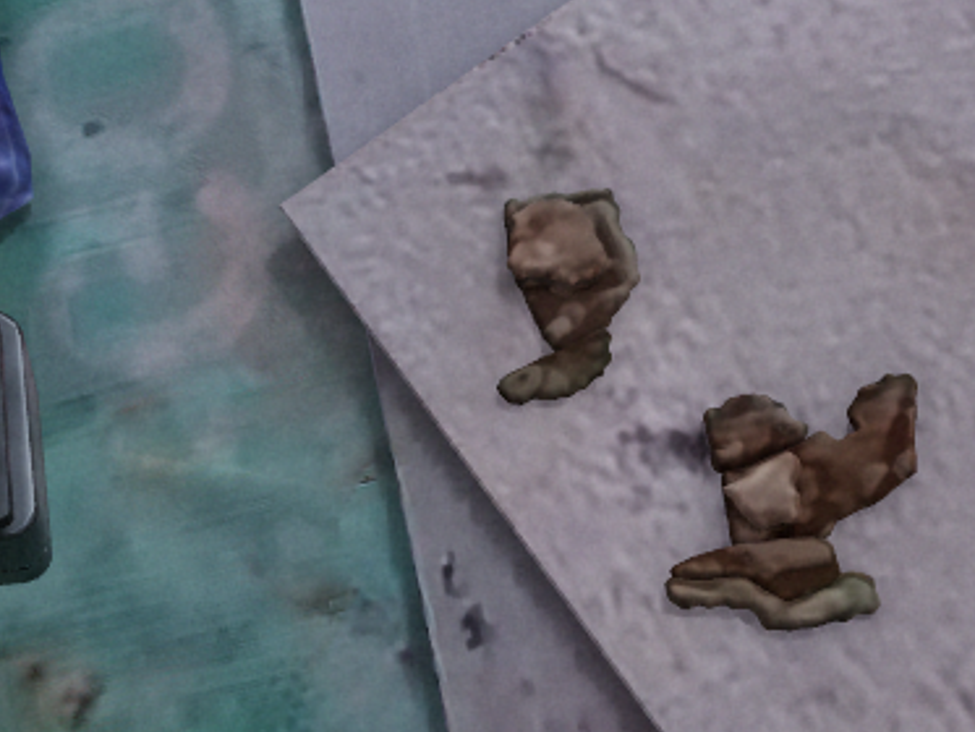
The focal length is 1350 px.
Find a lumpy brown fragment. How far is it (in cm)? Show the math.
Pixel: (550, 233)
Opposite edges: (510, 241), (600, 241)
Size in the image = 600 - 510 = 90 px
Real size ≈ 2.6 cm
Distance from the camera = focal length × real size / size in the image = 1350 × 2.6 / 90 = 39.0 cm
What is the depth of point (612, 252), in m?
0.38
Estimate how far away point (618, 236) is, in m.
0.38
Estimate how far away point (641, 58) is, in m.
0.40
